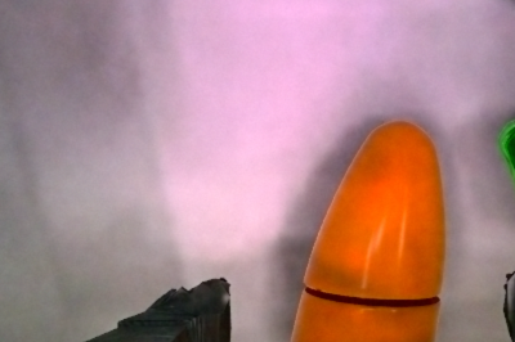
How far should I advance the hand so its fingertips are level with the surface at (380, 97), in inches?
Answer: Approx. 1.3 inches.
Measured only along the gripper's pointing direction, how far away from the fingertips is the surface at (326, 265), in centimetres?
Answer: Roughly 0.6 centimetres.
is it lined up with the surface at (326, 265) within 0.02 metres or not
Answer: Yep.
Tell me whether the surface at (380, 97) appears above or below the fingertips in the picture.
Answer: Above.
